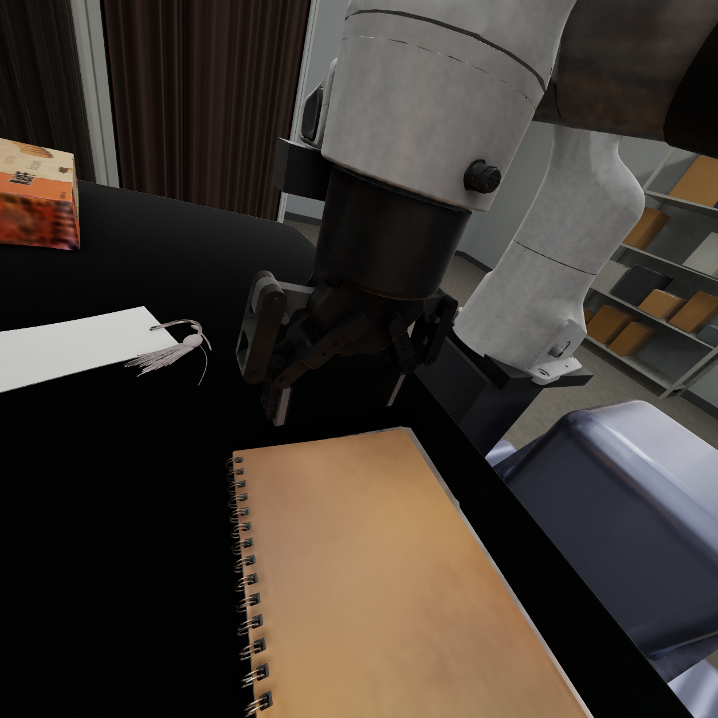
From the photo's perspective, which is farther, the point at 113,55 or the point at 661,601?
the point at 113,55

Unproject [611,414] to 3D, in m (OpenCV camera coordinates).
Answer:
(0.301, 0.066, 0.367)

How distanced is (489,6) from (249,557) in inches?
9.44

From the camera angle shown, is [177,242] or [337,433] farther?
[177,242]

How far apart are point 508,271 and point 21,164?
597 mm

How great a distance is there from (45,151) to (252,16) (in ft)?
2.416

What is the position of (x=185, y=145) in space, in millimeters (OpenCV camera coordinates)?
(-495, -610, 888)

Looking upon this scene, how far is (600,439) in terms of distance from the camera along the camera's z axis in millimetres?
335

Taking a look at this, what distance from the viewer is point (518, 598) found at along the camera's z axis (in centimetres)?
19.2

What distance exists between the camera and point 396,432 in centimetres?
26.2

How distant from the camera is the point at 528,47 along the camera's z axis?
102 millimetres

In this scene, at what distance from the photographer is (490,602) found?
0.578ft

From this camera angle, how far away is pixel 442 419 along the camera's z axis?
310 mm

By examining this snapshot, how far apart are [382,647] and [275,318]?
16.6 centimetres

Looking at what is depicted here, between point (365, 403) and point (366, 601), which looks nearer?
point (366, 601)

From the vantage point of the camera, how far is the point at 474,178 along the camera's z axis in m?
0.118

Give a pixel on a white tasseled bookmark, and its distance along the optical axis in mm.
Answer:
[55,353], 231 mm

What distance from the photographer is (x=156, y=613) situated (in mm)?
139

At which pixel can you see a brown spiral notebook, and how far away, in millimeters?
(430, 633), 156 millimeters
